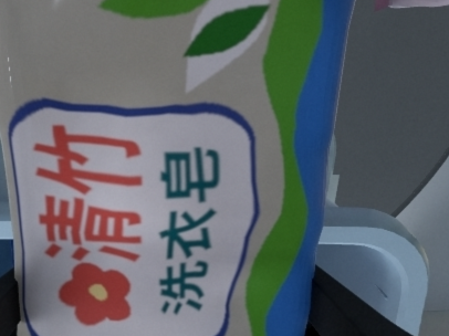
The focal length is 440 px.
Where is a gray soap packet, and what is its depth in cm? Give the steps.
Location: (124, 159)
Endpoints: (7, 186), (327, 188)
Size in pixels = √((327 − 7)² + (188 − 186)²) = 320 px
Real size ≈ 6.2 cm
Distance from the camera = focal length × real size / size in pixels = 440 × 6.2 / 320 = 8.5 cm
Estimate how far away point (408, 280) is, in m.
0.190
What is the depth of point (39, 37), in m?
0.076
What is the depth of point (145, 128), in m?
0.081
